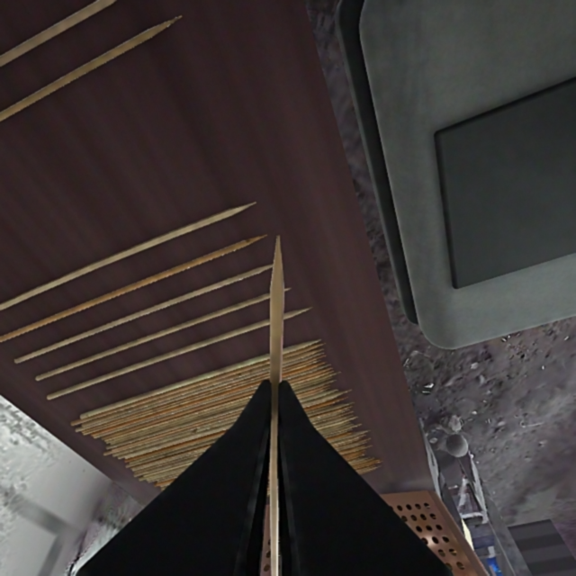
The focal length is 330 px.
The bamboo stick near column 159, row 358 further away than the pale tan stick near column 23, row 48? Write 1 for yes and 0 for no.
1
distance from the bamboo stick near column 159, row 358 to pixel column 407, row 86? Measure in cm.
Somewhere around 32.8 cm.
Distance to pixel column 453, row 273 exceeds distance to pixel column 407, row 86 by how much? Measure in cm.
Approximately 10.0 cm.
